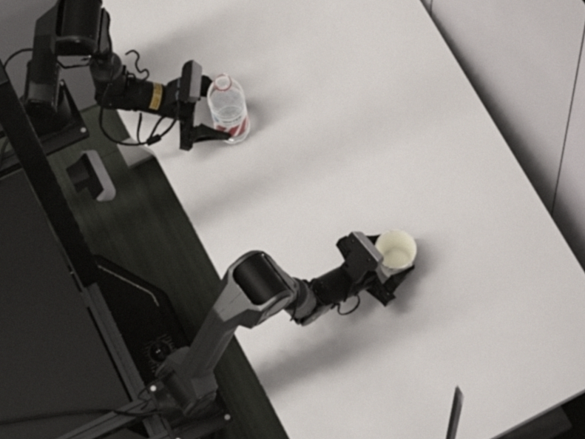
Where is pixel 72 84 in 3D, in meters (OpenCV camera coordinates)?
(-0.482, -0.297, 4.264)

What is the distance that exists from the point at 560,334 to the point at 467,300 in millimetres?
173

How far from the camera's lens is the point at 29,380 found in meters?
3.44

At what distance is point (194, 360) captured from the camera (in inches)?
124.47

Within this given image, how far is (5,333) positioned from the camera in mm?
3473

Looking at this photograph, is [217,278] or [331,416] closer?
[331,416]

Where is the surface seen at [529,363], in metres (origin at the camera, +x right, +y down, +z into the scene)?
(0.415, 0.252, 3.398)

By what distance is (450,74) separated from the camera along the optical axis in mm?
3593

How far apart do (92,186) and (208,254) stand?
1.567ft

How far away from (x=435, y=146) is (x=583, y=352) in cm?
46.4

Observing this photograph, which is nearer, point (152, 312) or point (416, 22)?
point (416, 22)

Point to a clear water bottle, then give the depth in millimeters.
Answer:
[231, 119], 3458 millimeters

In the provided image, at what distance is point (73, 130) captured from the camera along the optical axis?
356.4 centimetres

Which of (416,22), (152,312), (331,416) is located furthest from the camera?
(152,312)

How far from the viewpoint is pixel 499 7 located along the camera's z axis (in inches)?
129.86

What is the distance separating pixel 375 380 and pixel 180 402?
37.4 centimetres

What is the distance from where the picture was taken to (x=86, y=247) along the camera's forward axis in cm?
333.7

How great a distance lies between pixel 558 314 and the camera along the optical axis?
3425mm
